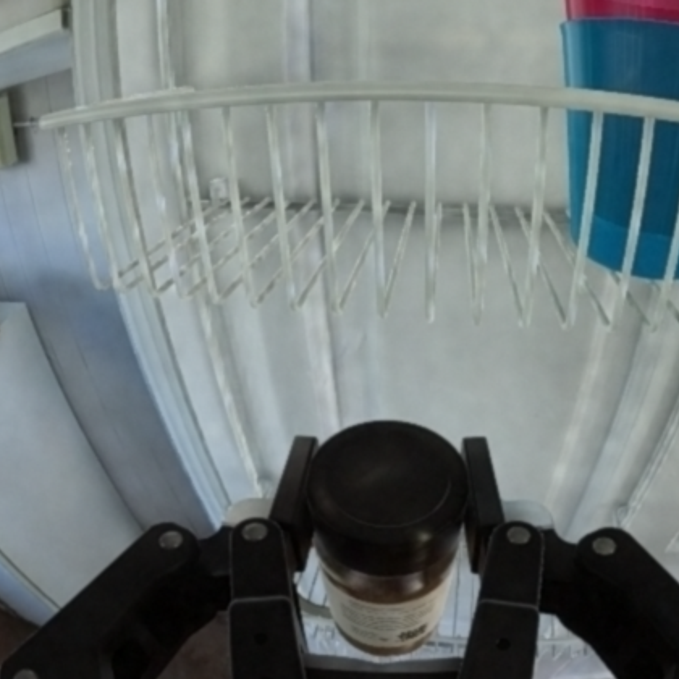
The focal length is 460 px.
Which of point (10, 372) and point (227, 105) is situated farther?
point (10, 372)

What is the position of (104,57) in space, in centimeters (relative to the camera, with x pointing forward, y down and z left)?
(26.0, -19.1, 18.0)

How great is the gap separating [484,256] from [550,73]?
0.134 metres

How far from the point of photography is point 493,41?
0.171 metres

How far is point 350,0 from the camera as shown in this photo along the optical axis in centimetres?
18.1

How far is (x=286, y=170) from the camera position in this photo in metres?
0.233

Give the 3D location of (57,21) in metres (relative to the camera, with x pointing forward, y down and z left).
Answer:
(0.248, -0.225, 0.230)

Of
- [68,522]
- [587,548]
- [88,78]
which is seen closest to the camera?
[587,548]

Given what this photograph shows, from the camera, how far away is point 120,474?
3.433ft

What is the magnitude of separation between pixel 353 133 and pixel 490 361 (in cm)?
15.6

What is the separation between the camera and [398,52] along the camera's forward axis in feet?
0.611

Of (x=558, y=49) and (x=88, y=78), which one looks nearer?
(x=558, y=49)

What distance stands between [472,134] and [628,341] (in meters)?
0.160

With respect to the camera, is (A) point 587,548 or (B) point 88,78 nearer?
(A) point 587,548

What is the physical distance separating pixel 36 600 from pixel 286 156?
3.479 ft

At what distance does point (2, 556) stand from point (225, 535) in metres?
0.924

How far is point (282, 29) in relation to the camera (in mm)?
190

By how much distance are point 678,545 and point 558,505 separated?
6.59 inches

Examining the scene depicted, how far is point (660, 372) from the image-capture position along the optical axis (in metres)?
0.241

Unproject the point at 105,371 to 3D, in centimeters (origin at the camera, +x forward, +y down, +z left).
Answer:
(84.9, 7.7, 46.7)

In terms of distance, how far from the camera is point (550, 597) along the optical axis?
8.7 centimetres

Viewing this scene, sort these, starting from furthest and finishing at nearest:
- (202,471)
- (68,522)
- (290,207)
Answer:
(68,522) > (202,471) > (290,207)

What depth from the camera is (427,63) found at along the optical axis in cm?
18.6
